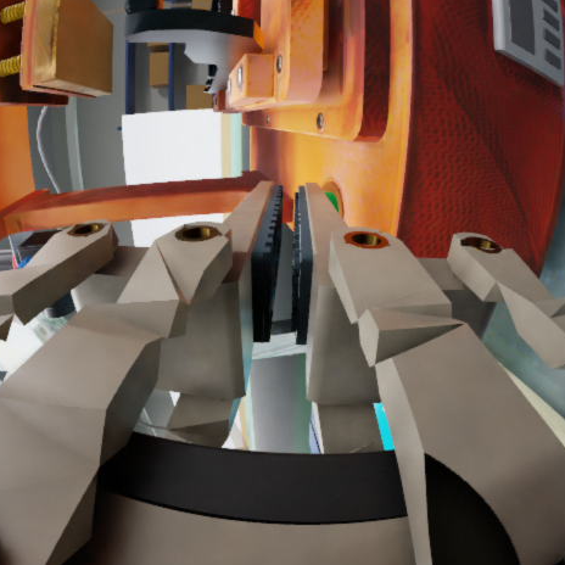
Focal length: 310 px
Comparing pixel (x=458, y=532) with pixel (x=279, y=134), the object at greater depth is pixel (x=279, y=134).
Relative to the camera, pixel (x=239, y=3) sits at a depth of 8.6 cm.
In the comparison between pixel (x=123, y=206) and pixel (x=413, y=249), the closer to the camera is pixel (x=413, y=249).
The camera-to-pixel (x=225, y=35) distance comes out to 6.4 cm.
